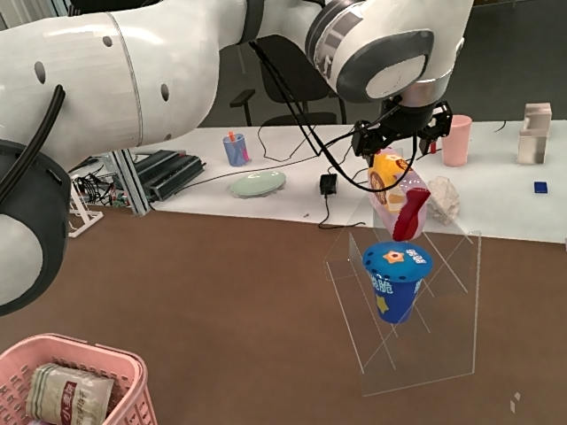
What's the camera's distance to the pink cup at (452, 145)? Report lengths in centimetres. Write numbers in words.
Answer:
One hundred thirty-three centimetres.
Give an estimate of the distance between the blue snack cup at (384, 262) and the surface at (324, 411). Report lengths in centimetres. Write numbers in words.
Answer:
Twenty-seven centimetres.
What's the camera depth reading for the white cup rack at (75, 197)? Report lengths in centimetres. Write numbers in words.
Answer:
One hundred forty-one centimetres.
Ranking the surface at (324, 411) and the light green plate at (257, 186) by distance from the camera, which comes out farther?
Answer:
The light green plate at (257, 186).
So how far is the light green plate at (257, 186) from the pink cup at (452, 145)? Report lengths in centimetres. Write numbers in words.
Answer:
Sixty-three centimetres.
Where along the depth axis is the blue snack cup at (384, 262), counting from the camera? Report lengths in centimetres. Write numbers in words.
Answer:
Sixty-six centimetres.
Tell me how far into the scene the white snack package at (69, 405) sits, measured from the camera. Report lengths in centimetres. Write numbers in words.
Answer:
Sixty-nine centimetres.
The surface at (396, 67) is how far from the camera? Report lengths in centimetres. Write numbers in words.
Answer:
Forty-five centimetres.
